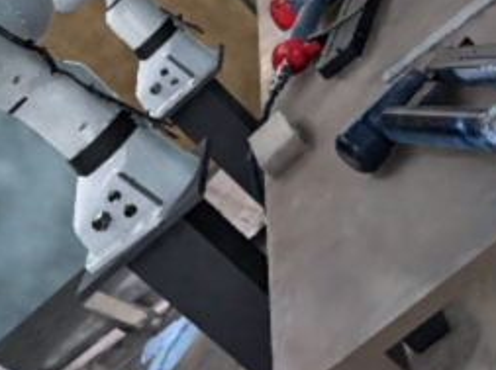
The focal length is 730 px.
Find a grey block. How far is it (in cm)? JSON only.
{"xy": [281, 139], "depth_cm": 82.2}
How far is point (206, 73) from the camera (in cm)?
156.6
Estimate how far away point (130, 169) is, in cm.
98.6
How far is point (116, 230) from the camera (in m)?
1.022
